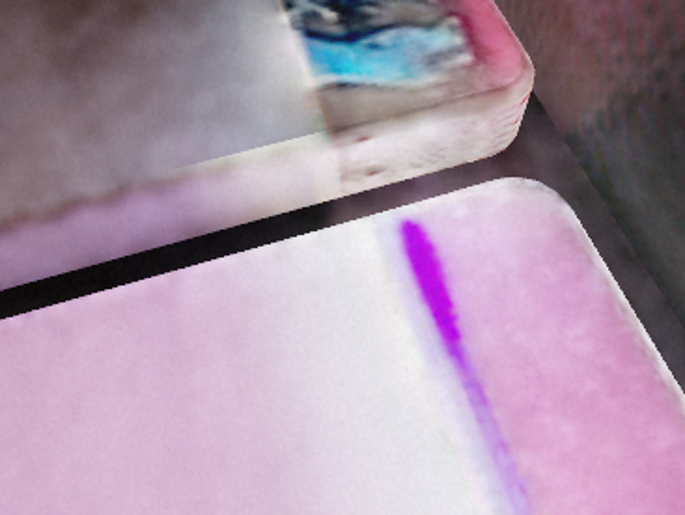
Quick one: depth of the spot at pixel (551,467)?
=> 9 cm
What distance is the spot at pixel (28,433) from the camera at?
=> 9 cm
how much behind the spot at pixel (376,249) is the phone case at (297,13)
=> 3 cm
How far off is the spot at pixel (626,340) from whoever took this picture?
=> 9 cm
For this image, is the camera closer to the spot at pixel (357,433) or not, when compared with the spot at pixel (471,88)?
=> yep
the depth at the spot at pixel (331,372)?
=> 9 cm
